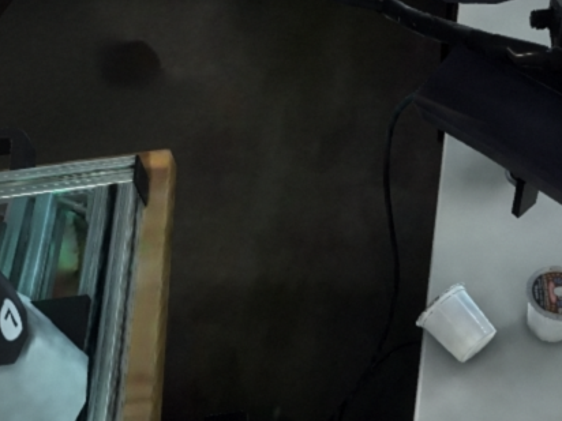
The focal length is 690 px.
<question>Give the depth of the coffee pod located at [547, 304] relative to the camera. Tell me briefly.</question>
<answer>0.503 m.</answer>
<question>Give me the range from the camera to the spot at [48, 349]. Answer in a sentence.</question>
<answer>I'd say 0.514 m.</answer>
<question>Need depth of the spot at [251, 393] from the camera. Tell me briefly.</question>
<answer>1.492 m from the camera.</answer>
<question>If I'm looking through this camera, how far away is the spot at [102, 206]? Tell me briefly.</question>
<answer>Around 0.680 m.</answer>
